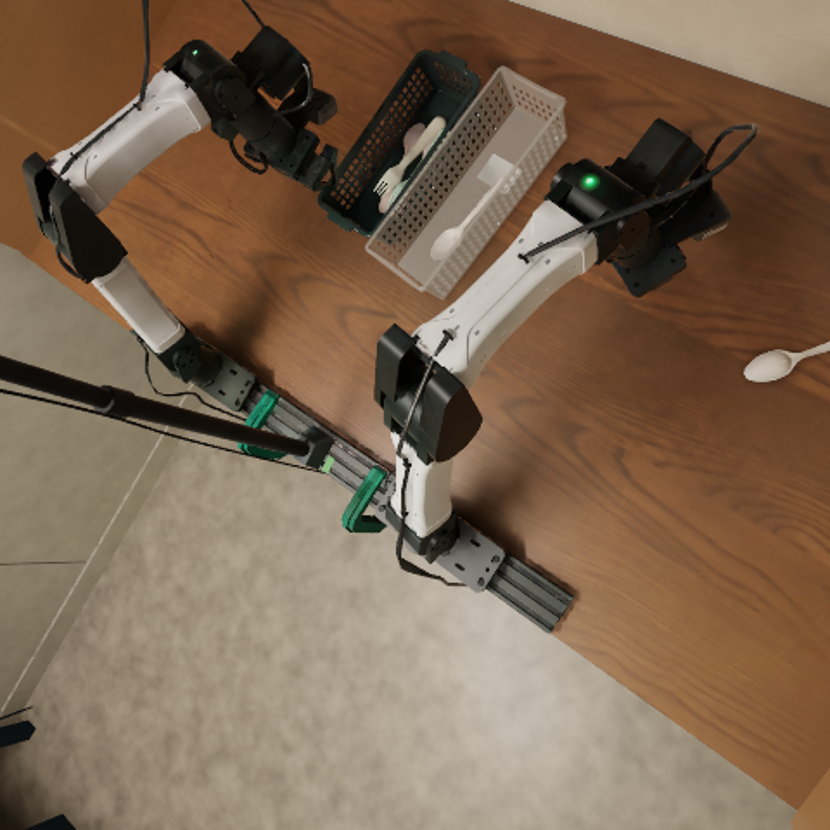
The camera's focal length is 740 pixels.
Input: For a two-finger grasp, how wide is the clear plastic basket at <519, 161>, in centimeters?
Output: 14.7 cm.
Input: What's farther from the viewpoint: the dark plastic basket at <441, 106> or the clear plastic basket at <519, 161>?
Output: The dark plastic basket.
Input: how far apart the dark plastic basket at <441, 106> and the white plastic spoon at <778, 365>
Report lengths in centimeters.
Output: 66.6 cm.
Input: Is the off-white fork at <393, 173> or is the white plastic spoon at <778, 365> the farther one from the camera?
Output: The off-white fork.
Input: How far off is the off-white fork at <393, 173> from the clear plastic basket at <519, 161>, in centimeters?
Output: 24.0 cm.
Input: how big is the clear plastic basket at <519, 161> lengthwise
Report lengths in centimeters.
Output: 34.4 cm.
